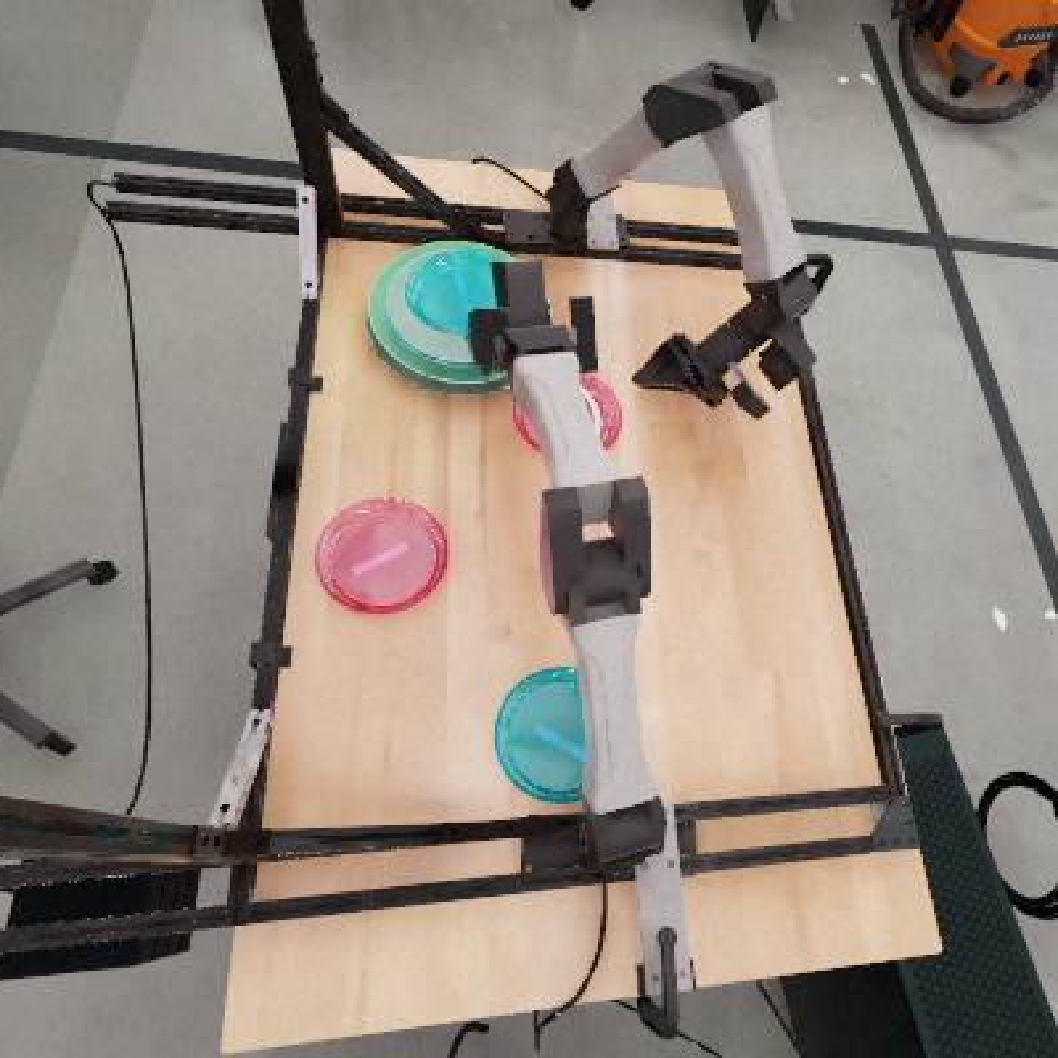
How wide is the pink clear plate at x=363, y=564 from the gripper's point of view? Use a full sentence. The span of the pink clear plate at x=363, y=564 from edge to edge is 16.0 cm.
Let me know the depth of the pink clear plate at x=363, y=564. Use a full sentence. The pink clear plate at x=363, y=564 has a depth from the camera of 90.9 cm.
